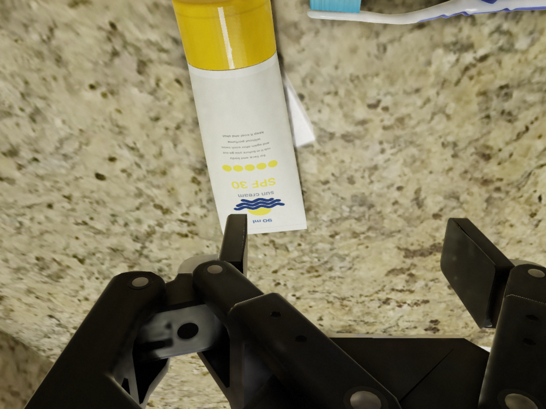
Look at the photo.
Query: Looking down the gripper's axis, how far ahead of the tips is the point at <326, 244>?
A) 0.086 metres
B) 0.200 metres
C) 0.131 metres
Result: C) 0.131 metres
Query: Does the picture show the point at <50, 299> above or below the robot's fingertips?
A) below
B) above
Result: A) below
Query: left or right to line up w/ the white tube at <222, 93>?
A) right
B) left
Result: B) left
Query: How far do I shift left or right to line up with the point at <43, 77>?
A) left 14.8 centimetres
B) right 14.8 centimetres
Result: A) left 14.8 centimetres
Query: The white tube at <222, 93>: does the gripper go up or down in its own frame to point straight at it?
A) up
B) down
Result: A) up
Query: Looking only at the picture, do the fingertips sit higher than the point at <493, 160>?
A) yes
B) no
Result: B) no
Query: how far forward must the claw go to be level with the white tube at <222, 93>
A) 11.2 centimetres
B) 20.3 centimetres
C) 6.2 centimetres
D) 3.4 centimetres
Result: C) 6.2 centimetres
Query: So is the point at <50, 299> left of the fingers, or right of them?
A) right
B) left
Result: B) left
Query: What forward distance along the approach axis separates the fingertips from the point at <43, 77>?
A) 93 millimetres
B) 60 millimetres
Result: A) 93 millimetres
